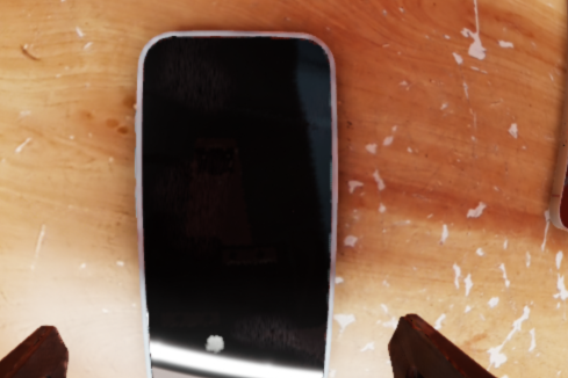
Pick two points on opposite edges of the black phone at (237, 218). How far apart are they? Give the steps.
Physical span: about 7.0 cm
Endpoints: (142, 218), (330, 218)
Apparent span = 330 - 142 = 188 px
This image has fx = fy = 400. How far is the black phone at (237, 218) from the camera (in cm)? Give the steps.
Depth = focal length * physical span / apparent span = 400 * 7.0 / 188 = 14.9 cm
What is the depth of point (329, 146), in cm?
14.4
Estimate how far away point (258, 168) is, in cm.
14.3
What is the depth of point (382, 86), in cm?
15.7
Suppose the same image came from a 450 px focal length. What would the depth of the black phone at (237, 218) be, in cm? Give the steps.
Depth = focal length * physical span / apparent span = 450 * 7.0 / 188 = 16.8 cm
